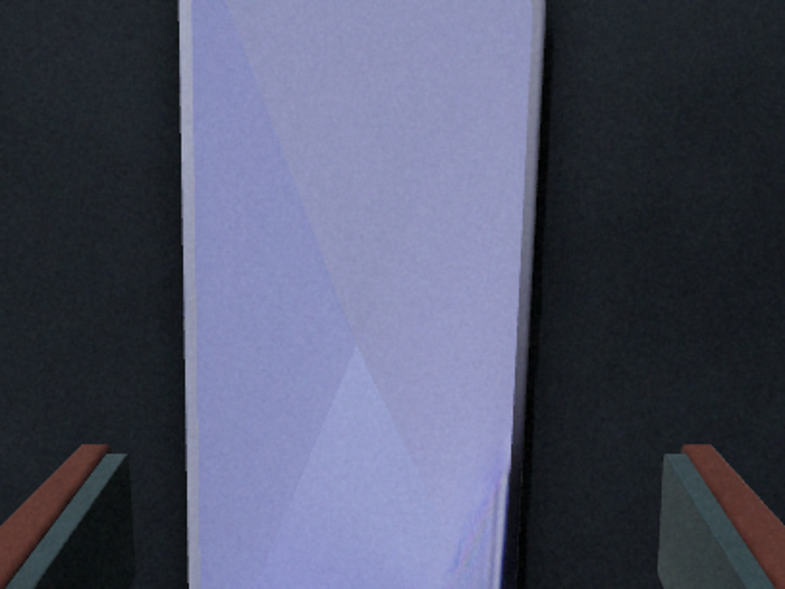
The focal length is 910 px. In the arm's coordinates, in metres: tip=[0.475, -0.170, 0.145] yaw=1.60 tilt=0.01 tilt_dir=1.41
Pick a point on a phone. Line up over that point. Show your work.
Phone: at (297, 194)
Spot straight below the gripper: (400, 371)
Gap right in the picture ≈ -0.021 m
Gap up in the picture ≈ 0.038 m
Picture right, in the arm's axes = (cos(yaw), sin(yaw)) = (cos(1.60), sin(1.60)) = (-0.029, 1.000)
Picture up, in the arm's axes = (-sin(yaw), cos(yaw)) = (-1.000, -0.029)
Move = gap right × picture right + gap up × picture up = -0.021 × (-0.029, 1.000) + 0.038 × (-1.000, -0.029) = (-0.037, -0.022) m
Target = tip + move = (0.475, -0.170) + (-0.037, -0.022) = (0.438, -0.192) m
Length of the move = √((-0.037)² + (-0.022)²) = 0.043 m
Already lined up (within 0.02 m)? 0.043 ≥ 0.02, so no
